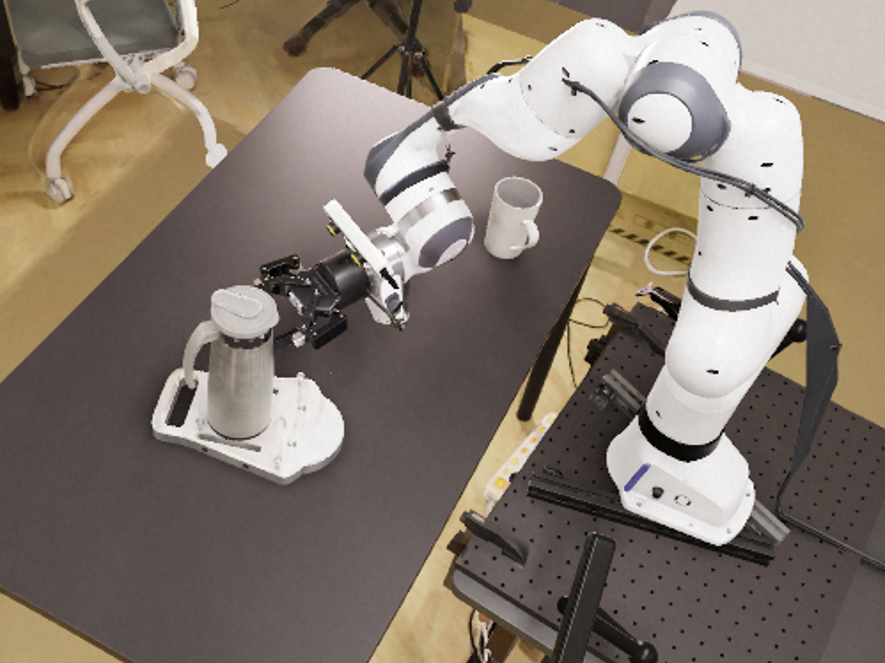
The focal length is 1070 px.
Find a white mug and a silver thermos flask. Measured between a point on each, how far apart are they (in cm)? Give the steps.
White mug: pixel (515, 210), depth ≈ 181.3 cm
Silver thermos flask: pixel (229, 360), depth ≈ 144.1 cm
Gap in the image plane ≈ 51.3 cm
Depth gap = 181.3 - 144.1 = 37.2 cm
Straight-line distance = sqrt(gap in the image plane^2 + depth gap^2) = sqrt(51.3^2 + 37.2^2) = 63.4 cm
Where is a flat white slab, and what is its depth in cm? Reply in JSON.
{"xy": [295, 444], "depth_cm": 158.0}
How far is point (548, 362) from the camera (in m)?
2.421
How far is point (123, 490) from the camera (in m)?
1.517
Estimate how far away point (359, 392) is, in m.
1.681
